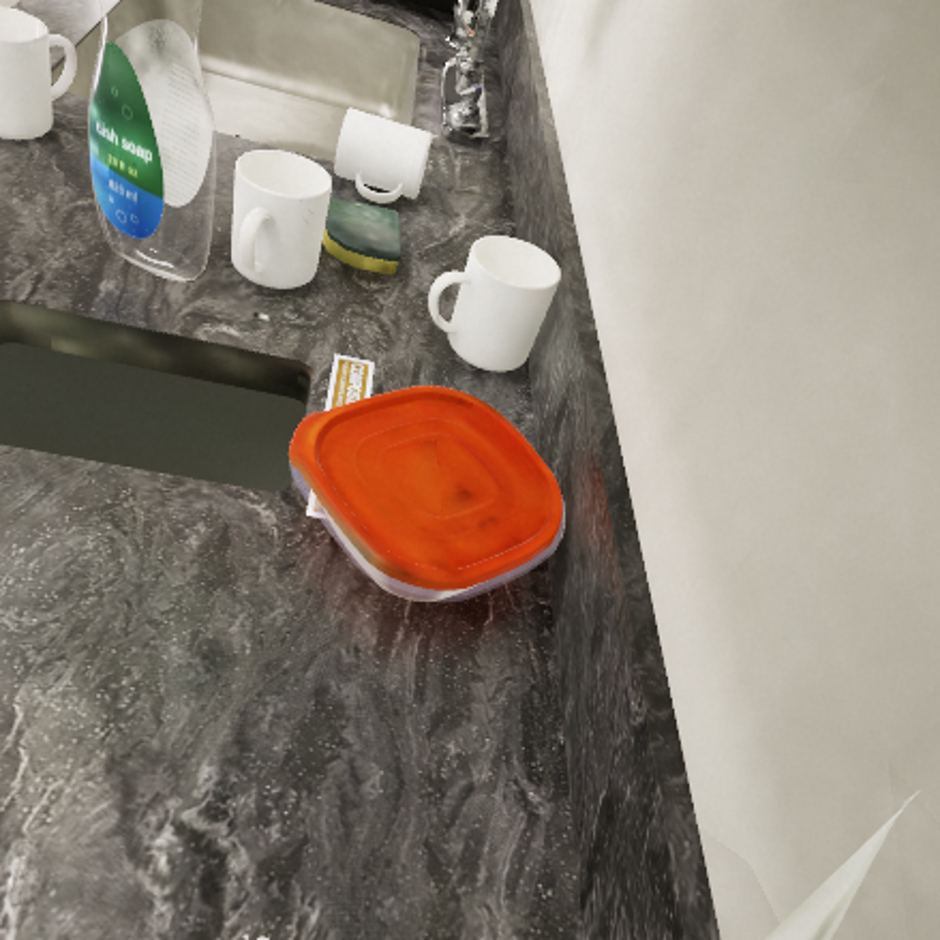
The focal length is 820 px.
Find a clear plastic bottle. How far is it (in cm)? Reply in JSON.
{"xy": [157, 33], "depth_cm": 55.0}
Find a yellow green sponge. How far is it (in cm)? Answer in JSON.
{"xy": [371, 232], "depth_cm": 78.0}
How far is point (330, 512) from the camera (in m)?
0.489
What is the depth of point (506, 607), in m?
0.536
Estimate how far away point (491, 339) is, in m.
0.681
